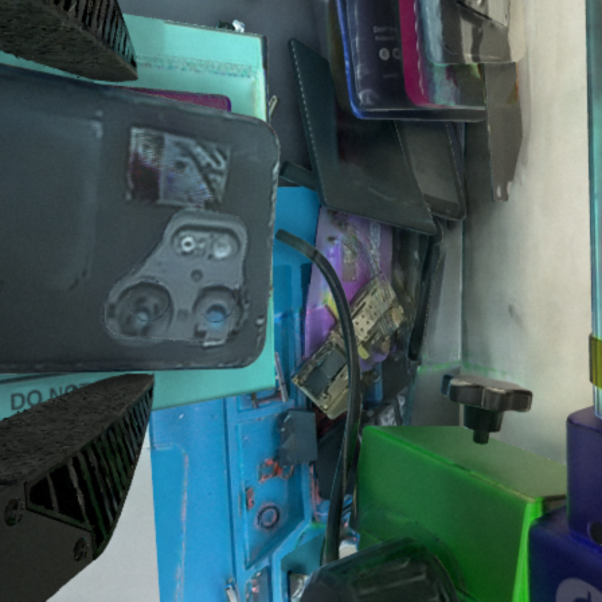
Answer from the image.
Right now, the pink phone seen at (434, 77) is 17.5 cm from the gripper tips.
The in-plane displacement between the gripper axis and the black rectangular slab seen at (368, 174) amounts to 3.5 cm right and 2.6 cm up.
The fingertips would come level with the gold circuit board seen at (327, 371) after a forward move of 16.5 cm.
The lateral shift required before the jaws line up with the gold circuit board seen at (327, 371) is 1.5 cm right.
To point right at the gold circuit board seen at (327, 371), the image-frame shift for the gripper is down.
